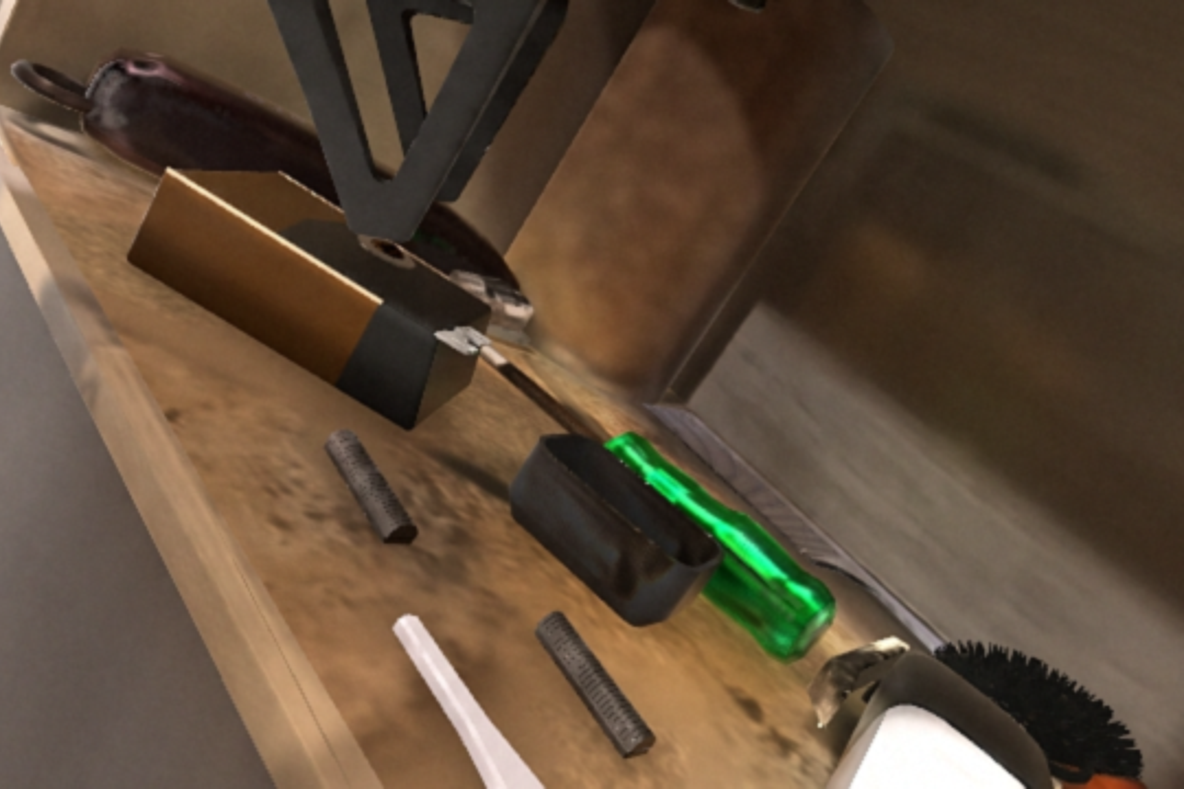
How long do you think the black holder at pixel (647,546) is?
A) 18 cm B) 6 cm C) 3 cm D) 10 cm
B) 6 cm
